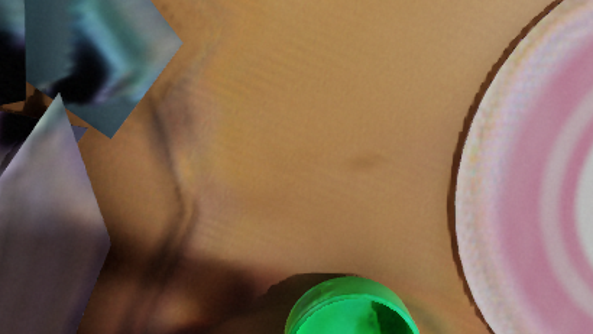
### Give me the depth of the point at column 530, row 91.
Approximately 13.4 cm

### Depth to the mauve-grey pointed scrap at column 20, row 249, please.
Approximately 13.0 cm

### distance the point at column 530, row 91 and the mauve-grey pointed scrap at column 20, row 249
Approximately 11.1 cm

### please estimate depth for the point at column 412, row 88
Approximately 13.5 cm

### Need depth of the point at column 580, row 295 from the camera.
Approximately 14.5 cm

### I'd like the distance from the camera to the point at column 541, row 93.
Approximately 13.4 cm

### Range to the point at column 261, row 279?
Approximately 14.4 cm

